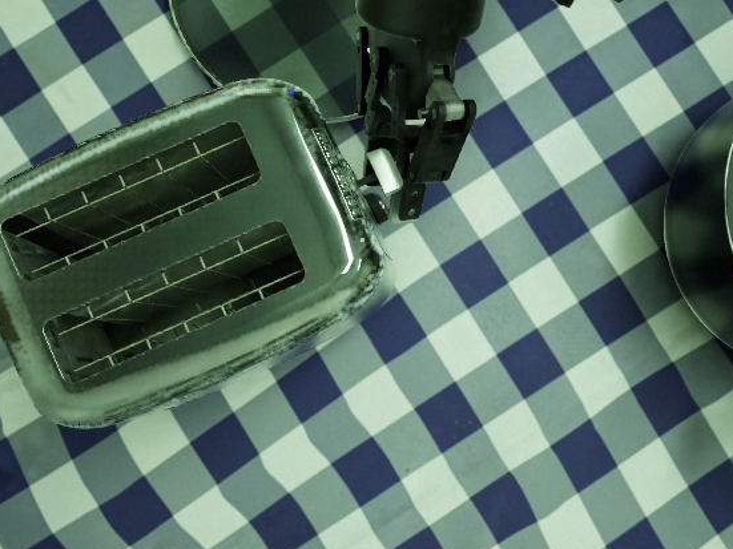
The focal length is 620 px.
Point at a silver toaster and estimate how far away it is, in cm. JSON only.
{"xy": [262, 218], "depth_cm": 32.7}
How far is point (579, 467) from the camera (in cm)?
50.9
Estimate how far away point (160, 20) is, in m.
0.521
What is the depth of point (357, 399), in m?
0.509
